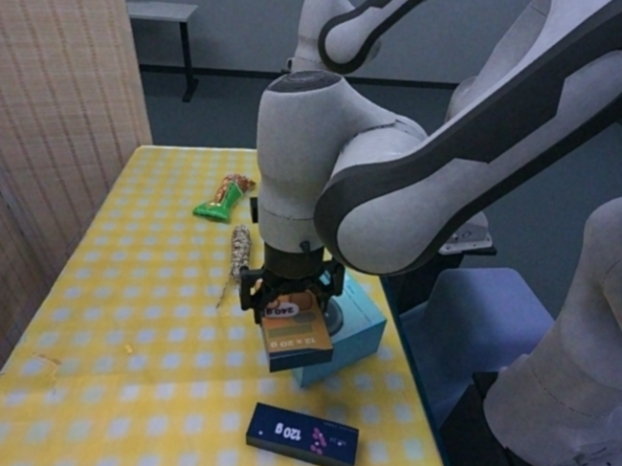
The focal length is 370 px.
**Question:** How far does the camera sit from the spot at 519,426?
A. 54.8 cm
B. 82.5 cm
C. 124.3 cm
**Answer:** A

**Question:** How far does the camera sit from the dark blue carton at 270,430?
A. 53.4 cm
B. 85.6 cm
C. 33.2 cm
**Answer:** A

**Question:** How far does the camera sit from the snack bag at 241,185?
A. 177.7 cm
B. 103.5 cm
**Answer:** B

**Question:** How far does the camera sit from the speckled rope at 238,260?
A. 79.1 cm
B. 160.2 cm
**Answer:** A

